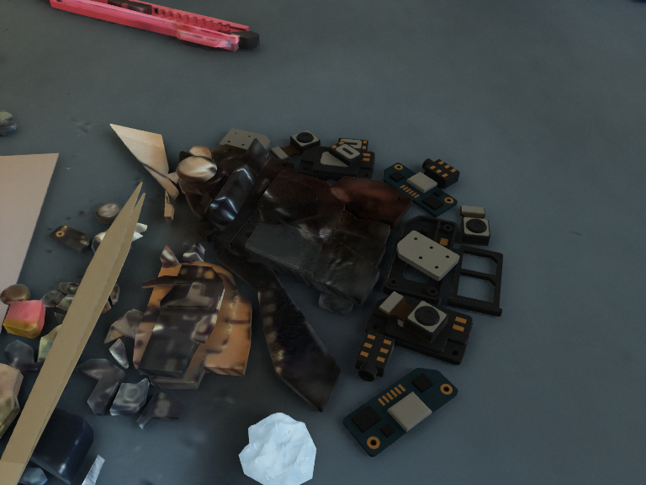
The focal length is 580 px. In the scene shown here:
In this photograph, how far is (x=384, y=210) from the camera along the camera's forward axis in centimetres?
20.0

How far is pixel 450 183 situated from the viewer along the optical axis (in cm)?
21.4

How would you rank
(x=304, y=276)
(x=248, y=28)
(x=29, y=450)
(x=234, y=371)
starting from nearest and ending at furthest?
(x=29, y=450), (x=234, y=371), (x=304, y=276), (x=248, y=28)

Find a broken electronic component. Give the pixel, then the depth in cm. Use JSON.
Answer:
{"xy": [184, 313], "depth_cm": 16.3}

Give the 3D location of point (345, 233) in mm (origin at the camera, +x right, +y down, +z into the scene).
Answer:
(7, -3, 191)

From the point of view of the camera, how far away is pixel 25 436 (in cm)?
13.4

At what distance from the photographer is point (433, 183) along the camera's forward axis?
0.695 ft

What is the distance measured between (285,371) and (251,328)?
0.019 metres

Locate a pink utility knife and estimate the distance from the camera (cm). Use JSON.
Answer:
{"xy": [187, 29], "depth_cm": 29.4}

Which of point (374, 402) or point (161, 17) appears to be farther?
point (161, 17)

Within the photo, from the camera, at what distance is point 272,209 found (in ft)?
0.621

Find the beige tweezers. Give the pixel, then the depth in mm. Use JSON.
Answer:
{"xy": [55, 375], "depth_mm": 144}

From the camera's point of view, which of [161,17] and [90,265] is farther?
[161,17]

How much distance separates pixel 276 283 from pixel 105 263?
50 mm

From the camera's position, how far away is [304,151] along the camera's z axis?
0.224 meters

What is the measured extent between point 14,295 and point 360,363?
0.103 metres

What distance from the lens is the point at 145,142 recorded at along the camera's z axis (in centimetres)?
22.6

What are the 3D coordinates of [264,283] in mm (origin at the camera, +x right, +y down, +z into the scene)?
(-18, 12, 177)

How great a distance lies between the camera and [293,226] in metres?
0.193
